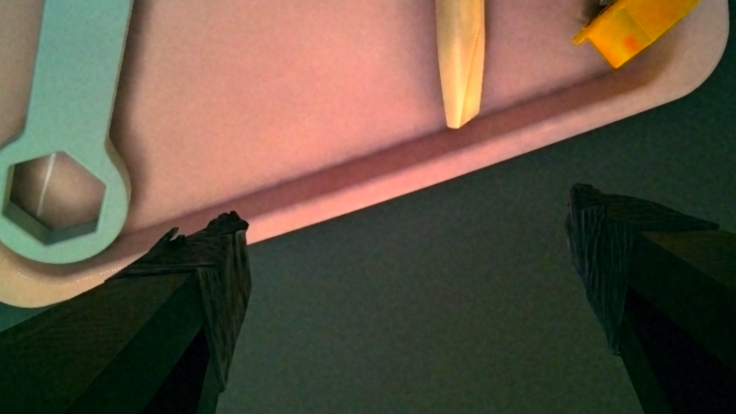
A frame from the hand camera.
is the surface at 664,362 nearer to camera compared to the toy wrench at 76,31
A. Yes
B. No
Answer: A.
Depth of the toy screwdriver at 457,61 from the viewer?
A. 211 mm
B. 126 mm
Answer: A.
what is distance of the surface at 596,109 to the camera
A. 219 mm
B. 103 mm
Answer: A.
